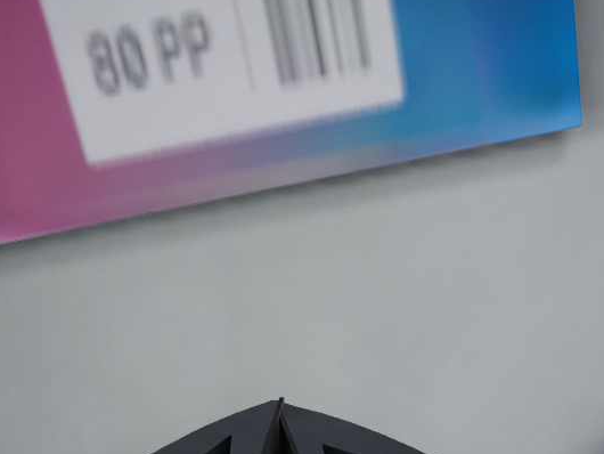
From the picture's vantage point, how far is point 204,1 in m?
0.162

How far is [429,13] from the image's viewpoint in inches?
6.51

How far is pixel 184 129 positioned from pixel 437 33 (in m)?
0.054

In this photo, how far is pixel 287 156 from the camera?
0.173m

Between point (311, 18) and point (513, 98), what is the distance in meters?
0.045

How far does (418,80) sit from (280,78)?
28 mm

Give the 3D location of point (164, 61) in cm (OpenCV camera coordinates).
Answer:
(-2.7, -3.3, 16.5)

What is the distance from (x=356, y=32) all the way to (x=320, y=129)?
0.021 meters

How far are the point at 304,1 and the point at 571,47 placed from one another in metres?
0.055

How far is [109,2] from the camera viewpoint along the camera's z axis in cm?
16.1

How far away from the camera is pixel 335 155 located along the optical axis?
174mm

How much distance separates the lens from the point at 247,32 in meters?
0.164

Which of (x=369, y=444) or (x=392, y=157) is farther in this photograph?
(x=392, y=157)

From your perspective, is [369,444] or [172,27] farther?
[172,27]

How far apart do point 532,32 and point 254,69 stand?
56 millimetres

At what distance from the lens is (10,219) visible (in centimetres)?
17.4

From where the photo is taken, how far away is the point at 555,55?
0.170m

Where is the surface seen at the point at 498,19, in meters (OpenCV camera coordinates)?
(0.039, -0.041, 0.167)

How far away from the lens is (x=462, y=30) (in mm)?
167

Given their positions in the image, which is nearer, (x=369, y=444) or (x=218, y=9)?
(x=369, y=444)

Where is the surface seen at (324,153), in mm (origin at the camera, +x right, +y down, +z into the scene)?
(5, -15, 174)
